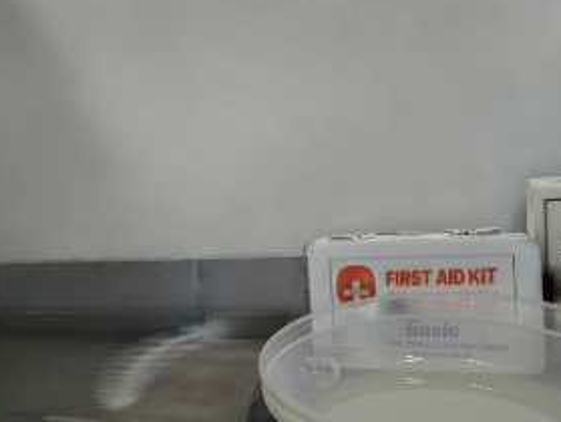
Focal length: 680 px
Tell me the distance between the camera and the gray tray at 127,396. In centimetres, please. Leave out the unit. 65.7
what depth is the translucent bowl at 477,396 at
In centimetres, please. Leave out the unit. 59.7
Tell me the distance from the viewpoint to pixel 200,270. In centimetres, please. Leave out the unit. 78.8
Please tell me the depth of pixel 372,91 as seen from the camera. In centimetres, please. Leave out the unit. 73.2
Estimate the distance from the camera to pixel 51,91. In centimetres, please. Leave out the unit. 79.3
